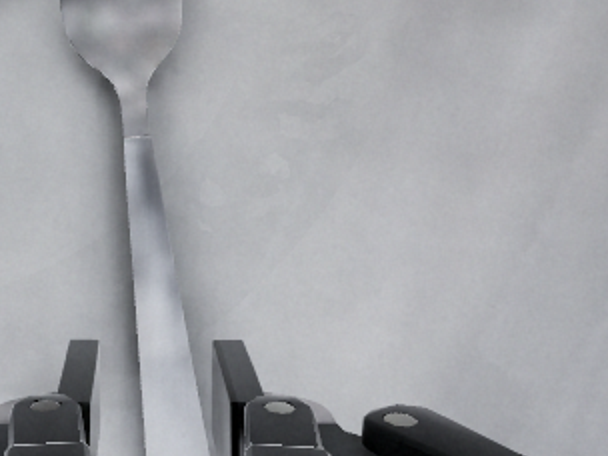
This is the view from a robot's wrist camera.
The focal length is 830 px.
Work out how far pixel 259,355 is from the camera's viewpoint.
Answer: I'd say 0.226 m.
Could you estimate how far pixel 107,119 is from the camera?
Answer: Around 0.193 m.
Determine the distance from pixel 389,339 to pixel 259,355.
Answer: Estimated: 0.034 m.
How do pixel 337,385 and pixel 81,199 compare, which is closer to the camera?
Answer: Pixel 81,199 is nearer.
